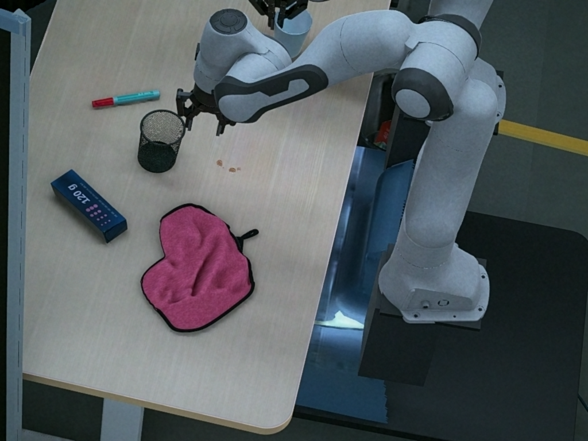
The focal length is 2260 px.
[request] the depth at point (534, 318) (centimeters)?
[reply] 512
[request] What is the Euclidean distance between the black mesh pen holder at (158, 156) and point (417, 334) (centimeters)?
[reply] 65
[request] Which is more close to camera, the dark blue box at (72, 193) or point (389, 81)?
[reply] dark blue box at (72, 193)
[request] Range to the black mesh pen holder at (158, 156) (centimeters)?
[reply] 465
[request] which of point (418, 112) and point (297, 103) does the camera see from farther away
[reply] point (297, 103)
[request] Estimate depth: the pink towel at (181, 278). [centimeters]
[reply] 447
